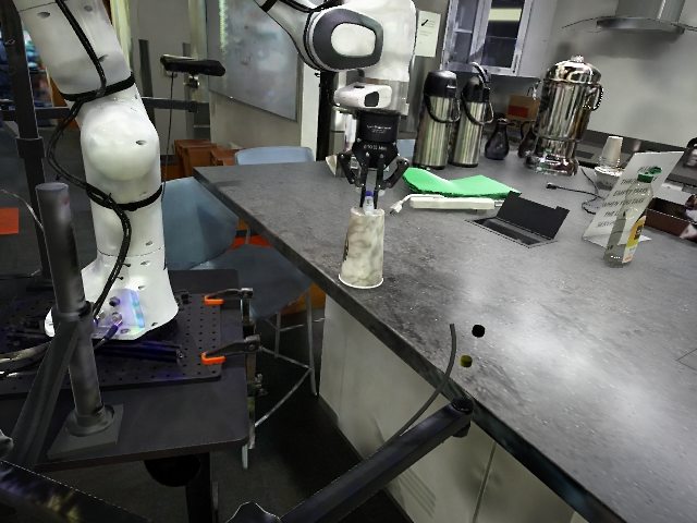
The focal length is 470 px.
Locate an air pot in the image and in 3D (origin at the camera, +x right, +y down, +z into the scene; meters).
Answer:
[426, 155], at (0.319, -0.436, 1.936)

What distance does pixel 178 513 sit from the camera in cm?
151.8

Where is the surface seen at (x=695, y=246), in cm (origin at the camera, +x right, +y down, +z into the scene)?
(97.5, -4.1, 132.6)

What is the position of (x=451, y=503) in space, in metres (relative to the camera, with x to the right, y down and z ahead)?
(0.276, 0.651, 1.267)

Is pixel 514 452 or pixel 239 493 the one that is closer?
pixel 514 452

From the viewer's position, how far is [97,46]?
0.673m

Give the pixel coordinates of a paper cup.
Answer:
(354, 264)

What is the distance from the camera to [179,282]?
1138 mm

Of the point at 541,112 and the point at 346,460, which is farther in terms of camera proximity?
the point at 541,112

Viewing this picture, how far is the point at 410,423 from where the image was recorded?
15.09 inches

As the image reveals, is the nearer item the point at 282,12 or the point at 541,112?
the point at 282,12

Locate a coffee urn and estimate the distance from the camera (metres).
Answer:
(571, 128), 1.974 metres

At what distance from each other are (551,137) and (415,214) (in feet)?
3.239

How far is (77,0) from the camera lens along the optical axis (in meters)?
0.643

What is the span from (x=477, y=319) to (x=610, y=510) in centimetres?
38.6

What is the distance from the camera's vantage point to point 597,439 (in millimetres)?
598

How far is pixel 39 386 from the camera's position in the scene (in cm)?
49.2

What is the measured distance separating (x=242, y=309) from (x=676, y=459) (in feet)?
2.674

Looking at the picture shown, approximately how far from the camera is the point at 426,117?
1.892 meters

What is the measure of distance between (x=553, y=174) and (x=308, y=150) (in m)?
1.228
